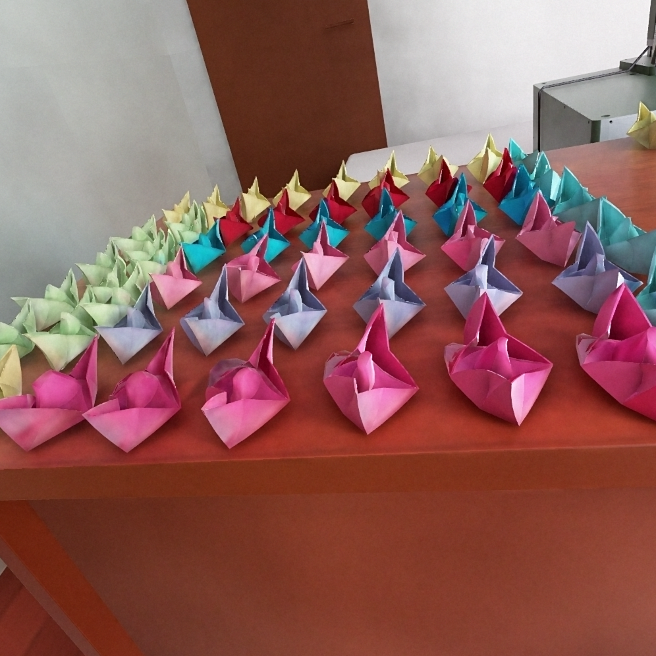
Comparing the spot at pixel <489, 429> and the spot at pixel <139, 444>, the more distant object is the spot at pixel <139, 444>.
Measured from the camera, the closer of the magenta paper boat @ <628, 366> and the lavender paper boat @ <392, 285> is the magenta paper boat.
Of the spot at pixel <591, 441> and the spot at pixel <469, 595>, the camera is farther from the spot at pixel <469, 595>.
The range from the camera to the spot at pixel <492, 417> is 21.7 centimeters.
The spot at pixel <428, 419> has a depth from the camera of 22.4 centimeters.
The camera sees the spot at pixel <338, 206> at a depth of 47.6 centimeters.
